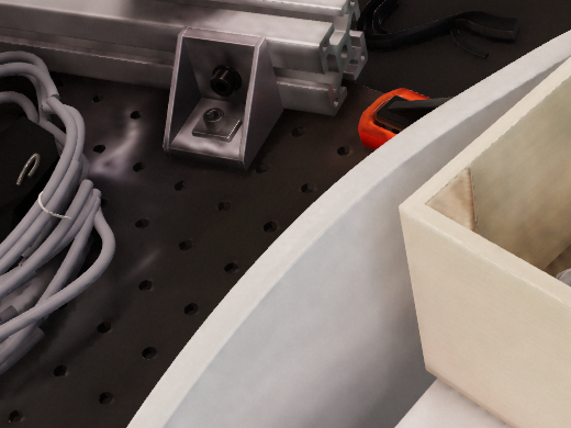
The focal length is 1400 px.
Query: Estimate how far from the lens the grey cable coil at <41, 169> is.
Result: 58.7 cm
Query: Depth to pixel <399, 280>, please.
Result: 36.3 cm
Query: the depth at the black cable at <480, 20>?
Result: 64.5 cm
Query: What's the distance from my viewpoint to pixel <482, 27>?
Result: 64.3 cm
